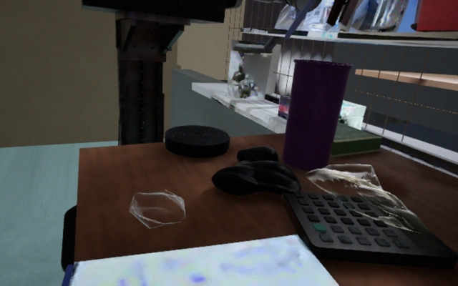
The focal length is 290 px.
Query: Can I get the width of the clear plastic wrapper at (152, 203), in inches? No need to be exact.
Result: 2
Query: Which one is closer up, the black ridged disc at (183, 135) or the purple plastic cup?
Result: purple plastic cup
